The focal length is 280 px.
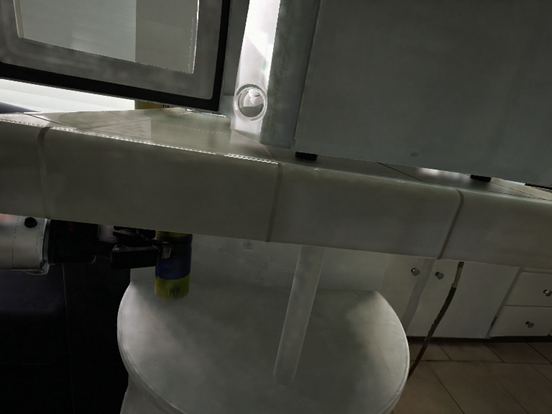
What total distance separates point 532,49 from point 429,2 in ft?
0.417

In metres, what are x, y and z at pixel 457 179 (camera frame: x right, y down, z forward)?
(0.226, -0.034, 0.348)

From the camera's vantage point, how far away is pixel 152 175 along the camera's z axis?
19.4 centimetres

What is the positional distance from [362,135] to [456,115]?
98 millimetres

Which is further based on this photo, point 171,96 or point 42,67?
point 171,96

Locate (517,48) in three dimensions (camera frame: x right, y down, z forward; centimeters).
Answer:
(21.6, -14.2, 25.1)

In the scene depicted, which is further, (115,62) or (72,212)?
(115,62)

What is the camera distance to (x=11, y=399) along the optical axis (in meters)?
0.776

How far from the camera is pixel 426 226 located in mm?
236

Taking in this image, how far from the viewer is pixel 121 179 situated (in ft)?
0.632

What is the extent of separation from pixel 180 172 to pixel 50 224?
10.58 inches

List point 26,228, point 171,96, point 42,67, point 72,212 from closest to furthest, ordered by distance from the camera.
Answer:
point 72,212, point 26,228, point 42,67, point 171,96

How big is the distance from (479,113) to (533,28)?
0.081 metres

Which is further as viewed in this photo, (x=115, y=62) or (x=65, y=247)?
(x=115, y=62)

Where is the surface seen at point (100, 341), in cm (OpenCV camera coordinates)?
(-45.0, 34.5, 72.2)

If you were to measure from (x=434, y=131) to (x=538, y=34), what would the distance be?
12.6cm

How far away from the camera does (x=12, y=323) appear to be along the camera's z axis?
63.4cm

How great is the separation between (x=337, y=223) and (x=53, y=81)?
590 mm

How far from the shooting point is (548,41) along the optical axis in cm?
25.9

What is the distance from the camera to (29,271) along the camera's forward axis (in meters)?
0.399

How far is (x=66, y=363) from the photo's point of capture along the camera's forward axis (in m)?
0.761

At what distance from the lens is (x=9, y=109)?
109.2cm

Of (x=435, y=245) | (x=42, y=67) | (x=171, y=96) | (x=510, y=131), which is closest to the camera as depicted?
(x=435, y=245)
